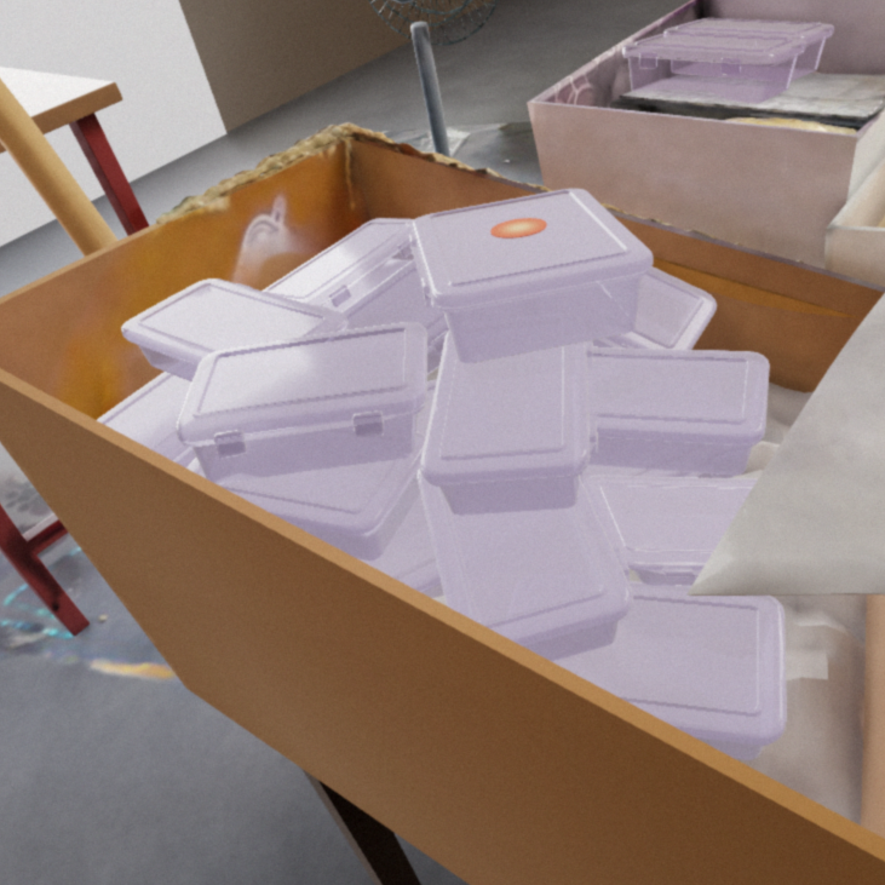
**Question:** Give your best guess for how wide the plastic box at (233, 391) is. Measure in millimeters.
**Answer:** Roughly 65 mm.

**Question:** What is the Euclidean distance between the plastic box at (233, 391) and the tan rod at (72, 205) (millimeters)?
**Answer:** Approximately 652 mm.

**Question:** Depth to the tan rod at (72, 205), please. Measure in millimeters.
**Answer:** That's 855 mm.

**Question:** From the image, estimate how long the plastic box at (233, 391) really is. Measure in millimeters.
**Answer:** Somewhere around 110 mm.

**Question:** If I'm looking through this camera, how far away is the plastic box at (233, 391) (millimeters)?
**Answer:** The depth is 361 mm.

